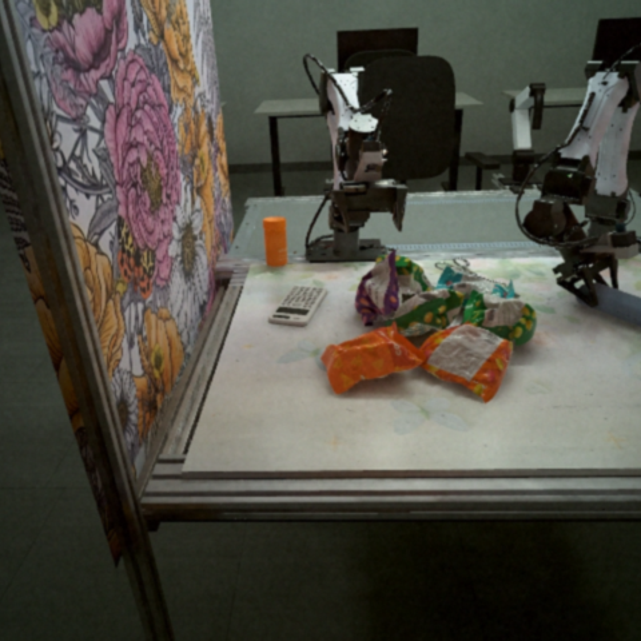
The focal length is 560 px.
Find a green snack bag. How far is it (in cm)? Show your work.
Pixel: (423, 317)
Edges: (424, 292), (431, 329)
Size in pixels = sqrt((431 - 424)^2 + (329 - 292)^2) = 38 px
True size ≈ 6.5 cm
Distance from the camera = focal length * true size / size in pixels = 560 * 6.5 / 38 = 95.8 cm
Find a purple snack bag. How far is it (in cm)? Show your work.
Pixel: (382, 289)
Edges: (356, 292), (399, 285)
Size in pixels = sqrt((399 - 356)^2 + (292 - 285)^2) = 44 px
True size ≈ 8.3 cm
Distance from the camera = focal length * true size / size in pixels = 560 * 8.3 / 44 = 105.6 cm
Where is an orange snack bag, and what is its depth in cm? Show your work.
Pixel: (347, 363)
Edges: (327, 372), (411, 342)
Size in pixels = sqrt((411 - 327)^2 + (372 - 342)^2) = 89 px
True size ≈ 14.6 cm
Distance from the camera = focal length * true size / size in pixels = 560 * 14.6 / 89 = 91.9 cm
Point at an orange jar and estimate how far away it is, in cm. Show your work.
Pixel: (277, 254)
Edges: (275, 229), (275, 266)
Size in pixels = 266 - 229 = 37 px
True size ≈ 8.7 cm
Distance from the camera = focal length * true size / size in pixels = 560 * 8.7 / 37 = 131.7 cm
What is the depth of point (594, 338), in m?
0.983
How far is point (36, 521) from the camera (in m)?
1.659
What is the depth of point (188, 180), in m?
1.133
